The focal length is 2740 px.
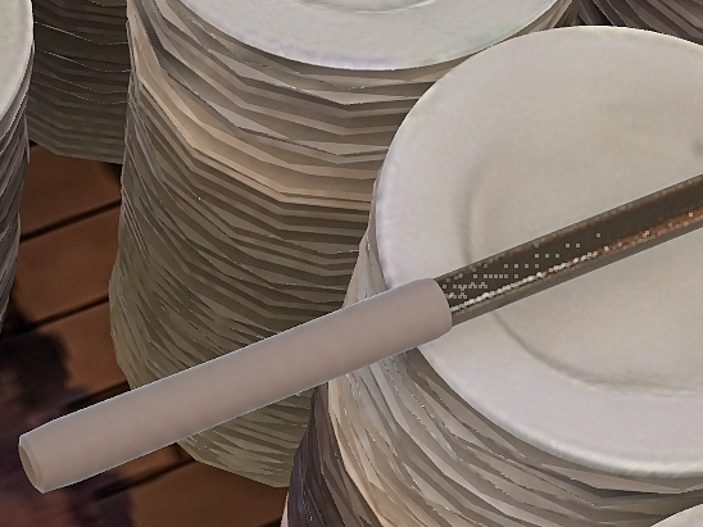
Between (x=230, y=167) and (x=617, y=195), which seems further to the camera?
(x=230, y=167)

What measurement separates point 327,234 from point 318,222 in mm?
15

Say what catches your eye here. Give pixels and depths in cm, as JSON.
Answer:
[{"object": "long thin rod", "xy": [62, 446], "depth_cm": 110.5}]

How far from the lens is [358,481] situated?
1.31 metres

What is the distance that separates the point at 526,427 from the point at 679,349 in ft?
0.32

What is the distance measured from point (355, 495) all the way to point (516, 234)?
0.17 meters

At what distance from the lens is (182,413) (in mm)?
1122

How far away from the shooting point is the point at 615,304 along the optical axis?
4.032 ft

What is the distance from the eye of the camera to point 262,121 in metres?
1.34

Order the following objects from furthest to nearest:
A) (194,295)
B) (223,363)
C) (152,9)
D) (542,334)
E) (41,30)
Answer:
(41,30), (194,295), (152,9), (542,334), (223,363)

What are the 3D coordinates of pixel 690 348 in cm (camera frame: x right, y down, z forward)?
(15.2, 3.8, 122.3)

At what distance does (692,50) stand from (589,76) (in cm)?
5.2

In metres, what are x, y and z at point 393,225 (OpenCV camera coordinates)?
(0.018, -0.017, 1.207)

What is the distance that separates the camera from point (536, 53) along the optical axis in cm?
126.8

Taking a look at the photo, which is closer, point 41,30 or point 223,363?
point 223,363

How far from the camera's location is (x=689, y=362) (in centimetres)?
121.8

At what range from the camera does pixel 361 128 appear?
1.32 m

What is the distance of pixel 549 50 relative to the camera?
1270mm
